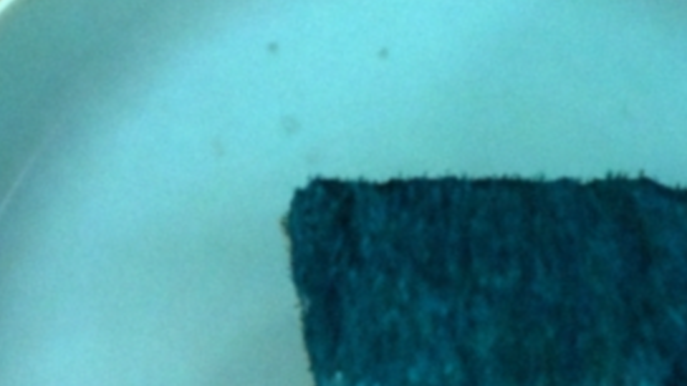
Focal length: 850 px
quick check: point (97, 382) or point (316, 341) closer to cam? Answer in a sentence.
The nearer one is point (316, 341).
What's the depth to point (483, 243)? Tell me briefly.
Approximately 8.6 centimeters.
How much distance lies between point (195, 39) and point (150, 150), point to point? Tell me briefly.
About 2.2 centimeters.
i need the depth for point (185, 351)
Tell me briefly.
14.7 centimeters from the camera.
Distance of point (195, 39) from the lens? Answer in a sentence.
It's roughly 16.0 centimeters from the lens.
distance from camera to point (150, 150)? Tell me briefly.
Somewhere near 15.7 centimeters.
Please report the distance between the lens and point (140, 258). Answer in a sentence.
Its depth is about 15.2 centimeters.
